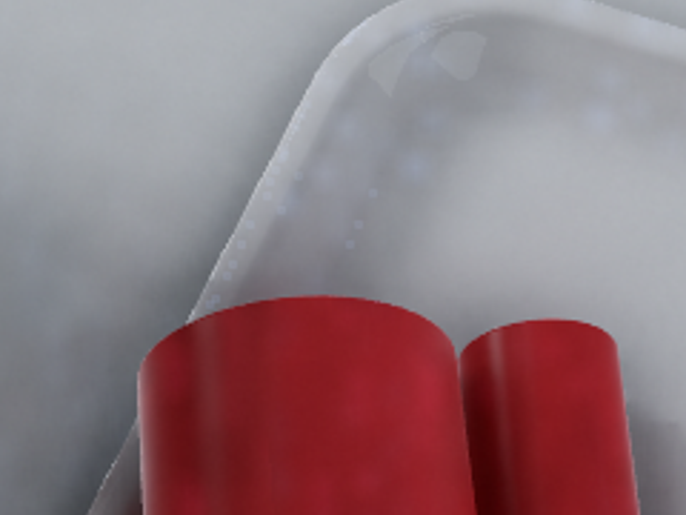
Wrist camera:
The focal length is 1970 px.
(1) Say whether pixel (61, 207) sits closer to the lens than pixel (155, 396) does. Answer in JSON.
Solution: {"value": false}
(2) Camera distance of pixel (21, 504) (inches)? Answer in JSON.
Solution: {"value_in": 11.9}
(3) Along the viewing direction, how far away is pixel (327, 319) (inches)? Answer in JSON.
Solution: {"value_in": 10.2}
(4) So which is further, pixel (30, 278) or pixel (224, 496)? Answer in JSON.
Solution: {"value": "pixel (30, 278)"}
